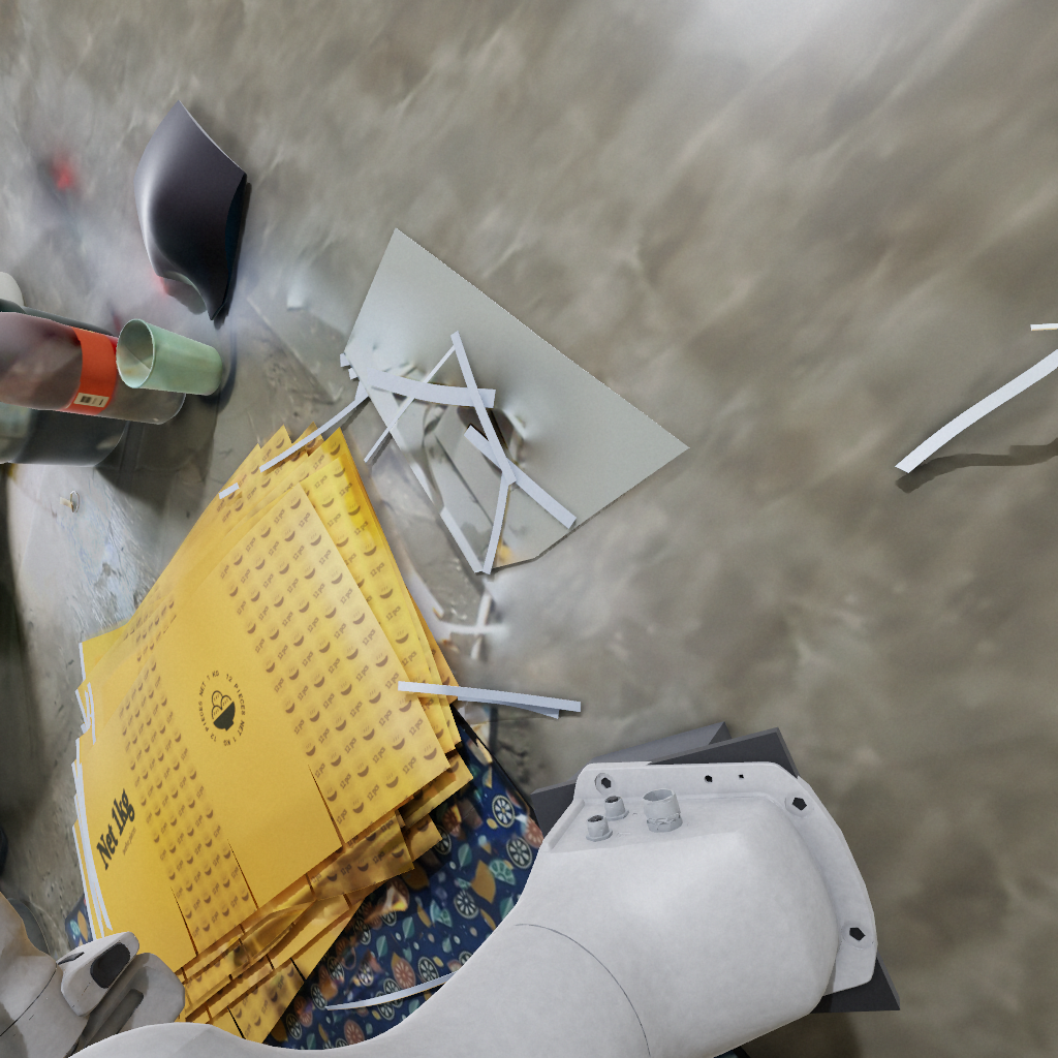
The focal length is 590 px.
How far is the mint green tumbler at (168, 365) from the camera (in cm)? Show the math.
Actual size ≈ 8.2 cm
Endpoints: (166, 390), (172, 331)
Apparent size = √((172 − 166)² + (390 − 331)²) = 59 px
Distance = focal length × actual size ÷ apparent size = 590 × 8.2 ÷ 59 = 82.0 cm
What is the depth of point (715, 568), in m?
0.54
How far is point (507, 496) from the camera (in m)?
0.64
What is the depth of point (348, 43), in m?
0.77
